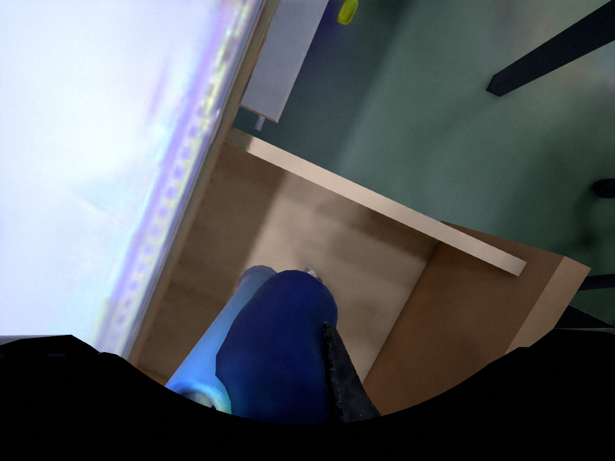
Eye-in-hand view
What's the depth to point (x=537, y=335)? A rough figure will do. 17 cm.
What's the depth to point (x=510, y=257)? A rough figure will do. 18 cm.
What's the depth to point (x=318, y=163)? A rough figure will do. 86 cm.
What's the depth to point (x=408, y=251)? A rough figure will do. 31 cm.
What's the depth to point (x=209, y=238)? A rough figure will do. 32 cm.
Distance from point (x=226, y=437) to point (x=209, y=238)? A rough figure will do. 32 cm.
